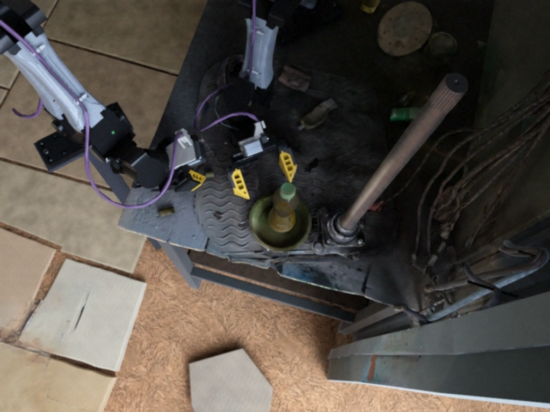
Operator: The cylindrical container @ x=443, y=51 or the surface at x=95, y=0, which one's closer?
1. the cylindrical container @ x=443, y=51
2. the surface at x=95, y=0
Robot: 1.
Operator: The rounded oblong container @ x=308, y=120 or the metal rod assembly @ x=431, y=116, which one's closer?
1. the rounded oblong container
2. the metal rod assembly
Robot: 2.
Operator: The surface at x=143, y=79 or the surface at x=449, y=59, which one's closer?
1. the surface at x=143, y=79
2. the surface at x=449, y=59
Robot: 2.
Operator: The surface at x=376, y=40 or the surface at x=26, y=355, which one's closer?
1. the surface at x=376, y=40
2. the surface at x=26, y=355
Robot: 1.
Operator: The surface at x=421, y=62 or the surface at x=332, y=319, which one's closer?
1. the surface at x=421, y=62
2. the surface at x=332, y=319
Robot: 1.
Operator: Estimate, in the real 3D scene, the distance from the rounded oblong container @ x=308, y=120 to the metal rod assembly @ x=431, y=116.
1. 2 feet
2. 1 foot
Robot: 1.
Operator: What is the Euclidean distance between the cylindrical container @ x=443, y=51 and the surface at x=332, y=319? Answer in feet. Round it.
Robot: 4 feet
